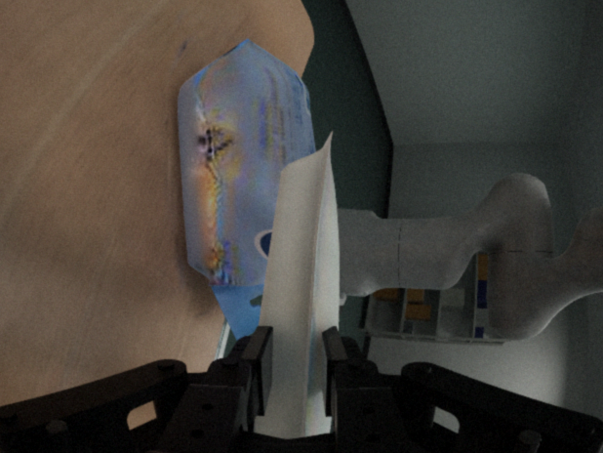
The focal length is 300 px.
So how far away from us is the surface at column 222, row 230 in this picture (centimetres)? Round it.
23
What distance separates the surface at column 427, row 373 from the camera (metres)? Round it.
0.07
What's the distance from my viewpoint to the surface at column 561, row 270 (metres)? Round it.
0.28
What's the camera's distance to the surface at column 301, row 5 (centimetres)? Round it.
46
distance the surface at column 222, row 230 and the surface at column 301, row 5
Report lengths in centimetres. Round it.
48
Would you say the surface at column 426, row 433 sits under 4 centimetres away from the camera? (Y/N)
N
